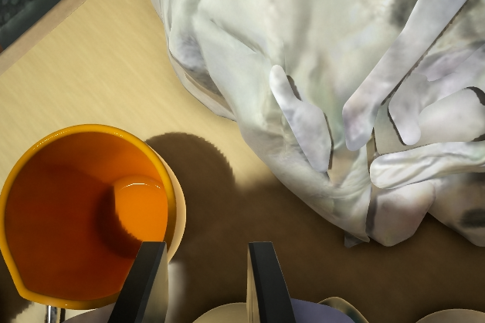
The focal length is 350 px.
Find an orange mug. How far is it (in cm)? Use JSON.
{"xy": [79, 245], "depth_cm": 21.6}
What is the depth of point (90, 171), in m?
0.219
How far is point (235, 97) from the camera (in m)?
0.173
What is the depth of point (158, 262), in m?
0.089
